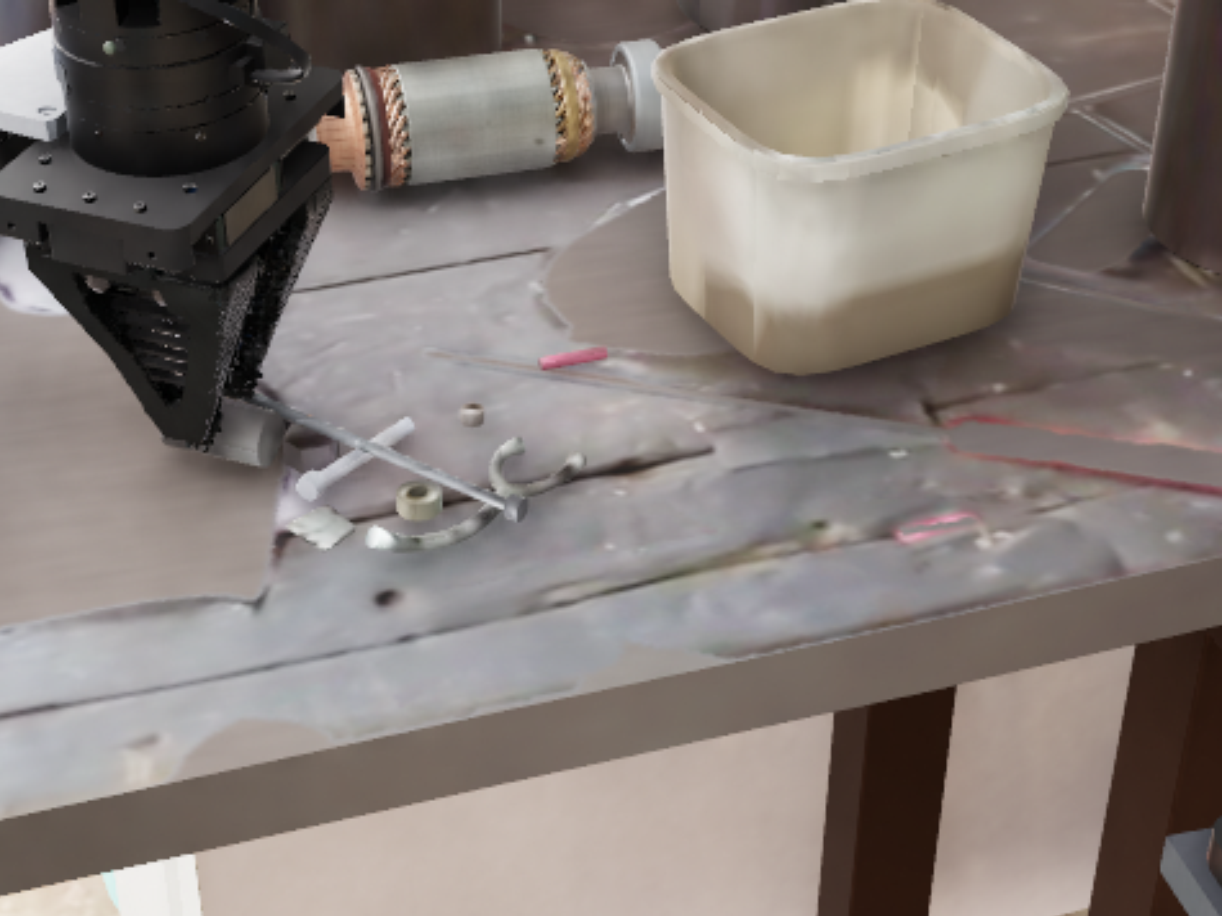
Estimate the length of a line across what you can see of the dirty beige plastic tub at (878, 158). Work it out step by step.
Actual size ≈ 12.5 cm
Opposite edges: (666, 202), (1044, 167)
Size in pixels = sqrt((1044 - 666)^2 + (202 - 167)^2) = 380 px
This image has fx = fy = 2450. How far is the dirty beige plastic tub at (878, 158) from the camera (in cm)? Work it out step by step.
Depth = focal length * actual size / size in pixels = 2450 * 12.5 / 380 = 80.6 cm
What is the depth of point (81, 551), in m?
0.740
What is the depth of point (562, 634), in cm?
70.4
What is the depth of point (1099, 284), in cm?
85.8
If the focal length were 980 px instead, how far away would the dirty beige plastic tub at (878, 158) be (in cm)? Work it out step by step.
Depth = focal length * actual size / size in pixels = 980 * 12.5 / 380 = 32.2 cm
